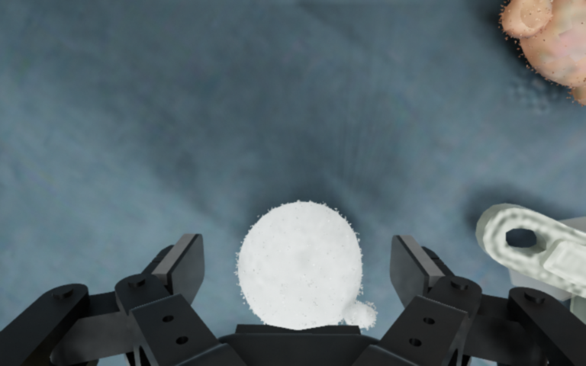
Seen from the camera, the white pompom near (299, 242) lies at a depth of 13.5 centimetres.
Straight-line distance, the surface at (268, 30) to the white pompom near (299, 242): 10.0 centimetres.
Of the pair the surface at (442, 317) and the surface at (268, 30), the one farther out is the surface at (268, 30).
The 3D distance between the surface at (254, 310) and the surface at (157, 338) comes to 8.2 centimetres.
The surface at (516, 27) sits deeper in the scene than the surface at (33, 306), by 3.8 centimetres.
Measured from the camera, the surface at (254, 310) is 15.0 centimetres away.
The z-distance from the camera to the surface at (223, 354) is 6.5 centimetres.
